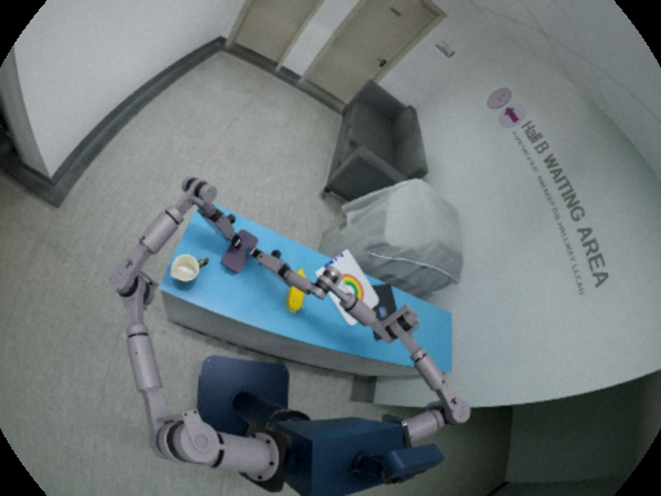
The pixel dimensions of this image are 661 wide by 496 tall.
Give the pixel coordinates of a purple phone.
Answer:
(233,262)

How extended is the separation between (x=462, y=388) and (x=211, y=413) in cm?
146.8

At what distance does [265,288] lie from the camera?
3.125 feet

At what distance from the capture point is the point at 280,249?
3.461 ft

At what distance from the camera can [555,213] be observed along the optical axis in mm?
1163

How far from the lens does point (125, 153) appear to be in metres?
1.53

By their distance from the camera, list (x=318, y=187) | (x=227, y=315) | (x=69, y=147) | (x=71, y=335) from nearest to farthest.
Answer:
(x=227, y=315) → (x=71, y=335) → (x=69, y=147) → (x=318, y=187)

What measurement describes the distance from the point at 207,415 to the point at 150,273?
0.95 m

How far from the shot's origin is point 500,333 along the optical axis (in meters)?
1.25

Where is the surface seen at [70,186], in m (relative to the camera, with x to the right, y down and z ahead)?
(-1.915, -0.451, 1.182)

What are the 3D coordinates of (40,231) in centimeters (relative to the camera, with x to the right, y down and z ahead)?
(-198.3, -11.0, 96.5)

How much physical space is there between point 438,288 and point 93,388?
2.33m

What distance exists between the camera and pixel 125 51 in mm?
1115

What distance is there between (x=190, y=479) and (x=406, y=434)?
1.49 m

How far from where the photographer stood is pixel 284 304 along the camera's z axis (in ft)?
3.19

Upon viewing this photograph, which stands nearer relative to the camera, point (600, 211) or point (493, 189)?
point (600, 211)

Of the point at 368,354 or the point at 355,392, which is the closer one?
the point at 368,354

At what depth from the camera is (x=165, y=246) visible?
1.53 m
